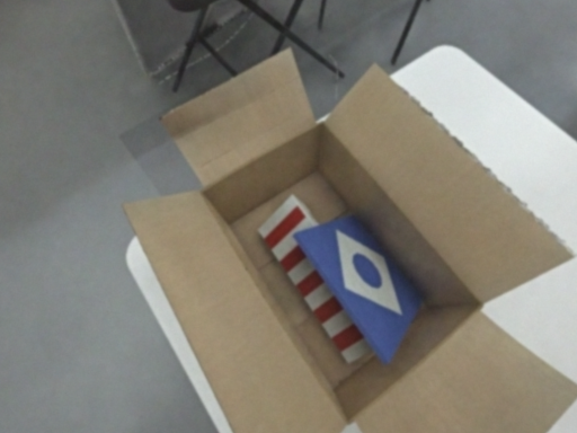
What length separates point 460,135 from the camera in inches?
15.33

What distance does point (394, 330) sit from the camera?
0.24 meters

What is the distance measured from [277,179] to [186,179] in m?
1.06

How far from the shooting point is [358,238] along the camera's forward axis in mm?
312

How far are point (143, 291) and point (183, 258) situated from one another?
156 millimetres

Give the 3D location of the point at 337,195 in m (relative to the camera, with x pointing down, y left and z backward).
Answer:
(-0.028, -0.066, -0.361)

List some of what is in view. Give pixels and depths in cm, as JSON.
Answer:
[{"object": "blue rectangular panel", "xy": [366, 300], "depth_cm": 24.4}]

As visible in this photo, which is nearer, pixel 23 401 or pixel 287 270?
pixel 287 270

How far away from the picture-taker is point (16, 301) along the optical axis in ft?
3.74

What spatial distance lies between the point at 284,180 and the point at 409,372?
22.9cm

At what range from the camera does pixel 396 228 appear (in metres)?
0.27

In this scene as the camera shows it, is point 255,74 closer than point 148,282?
Yes

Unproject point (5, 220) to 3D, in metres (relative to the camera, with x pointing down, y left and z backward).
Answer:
(0.013, 1.191, -1.257)

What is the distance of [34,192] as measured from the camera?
51.04 inches

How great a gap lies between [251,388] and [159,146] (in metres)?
1.38

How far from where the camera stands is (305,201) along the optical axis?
14.05 inches

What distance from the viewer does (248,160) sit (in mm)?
268

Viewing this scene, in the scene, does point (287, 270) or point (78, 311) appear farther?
point (78, 311)
